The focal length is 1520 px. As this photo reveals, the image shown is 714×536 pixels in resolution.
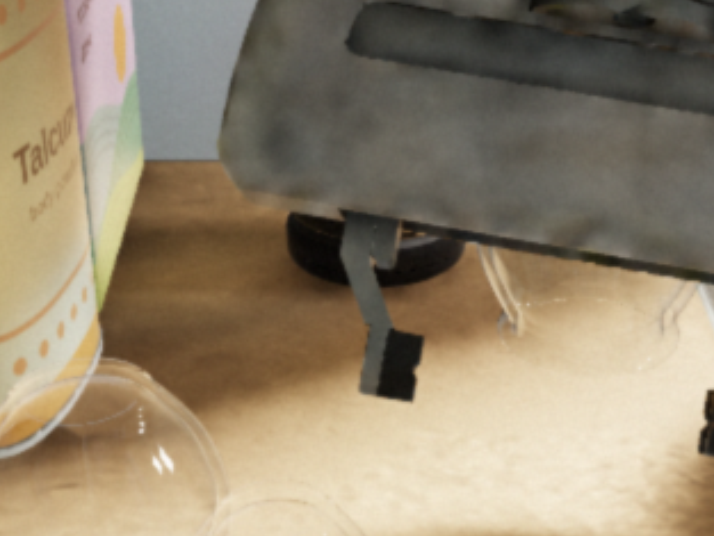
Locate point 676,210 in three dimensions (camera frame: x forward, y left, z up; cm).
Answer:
(38.7, -8.1, 1.5)

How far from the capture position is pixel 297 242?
0.649 meters

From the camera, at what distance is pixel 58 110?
0.532 meters

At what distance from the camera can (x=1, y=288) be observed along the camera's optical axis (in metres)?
0.508

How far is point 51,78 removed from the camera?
0.524 m

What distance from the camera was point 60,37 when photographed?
53.3 cm

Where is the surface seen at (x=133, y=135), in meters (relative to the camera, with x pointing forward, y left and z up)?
(0.731, 0.106, 0.063)

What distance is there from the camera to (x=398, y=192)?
391 millimetres

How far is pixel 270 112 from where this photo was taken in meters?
0.394

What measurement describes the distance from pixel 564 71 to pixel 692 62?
0.033m

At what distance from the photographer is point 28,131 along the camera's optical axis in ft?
1.663

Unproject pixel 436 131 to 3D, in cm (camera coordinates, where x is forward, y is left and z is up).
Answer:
(39.2, -2.1, 3.5)

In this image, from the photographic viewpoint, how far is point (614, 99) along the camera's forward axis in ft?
1.284
